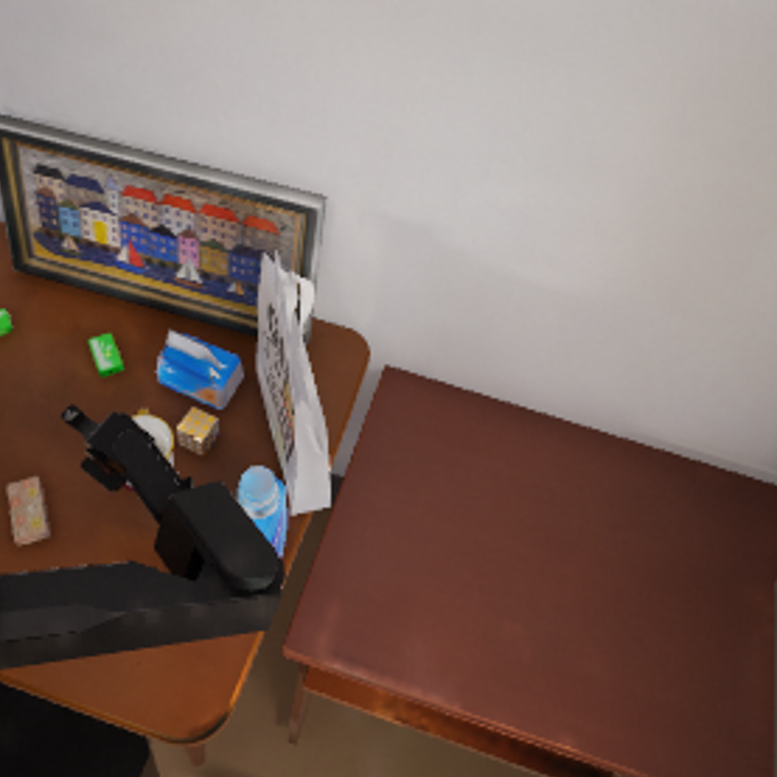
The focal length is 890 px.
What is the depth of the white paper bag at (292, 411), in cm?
152.2
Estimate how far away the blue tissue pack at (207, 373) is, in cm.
162.3
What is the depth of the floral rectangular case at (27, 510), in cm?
156.1
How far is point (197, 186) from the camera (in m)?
1.538
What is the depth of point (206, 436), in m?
1.538
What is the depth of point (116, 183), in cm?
160.3
